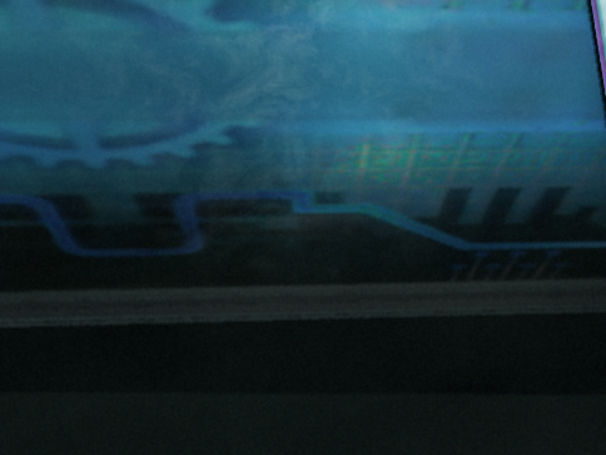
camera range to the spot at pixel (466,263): 4.0 inches
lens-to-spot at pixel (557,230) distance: 4.1 inches
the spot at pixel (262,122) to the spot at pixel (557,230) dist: 1.3 inches
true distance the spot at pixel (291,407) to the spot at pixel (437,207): 1.0 inches
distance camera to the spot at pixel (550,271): 4.0 inches
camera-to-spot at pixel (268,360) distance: 3.9 inches
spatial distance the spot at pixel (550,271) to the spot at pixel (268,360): 1.2 inches
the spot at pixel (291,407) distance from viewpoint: 3.8 inches
